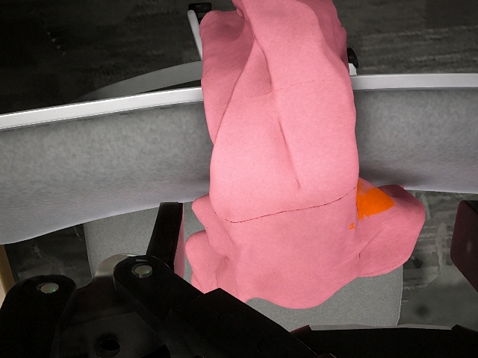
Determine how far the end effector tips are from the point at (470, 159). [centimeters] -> 14
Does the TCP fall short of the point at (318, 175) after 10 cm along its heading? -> no
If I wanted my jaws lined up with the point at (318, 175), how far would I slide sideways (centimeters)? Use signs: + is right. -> 1
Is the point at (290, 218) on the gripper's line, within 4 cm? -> yes
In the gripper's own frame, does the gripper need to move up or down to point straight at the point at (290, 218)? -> down
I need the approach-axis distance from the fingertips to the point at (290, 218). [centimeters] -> 5
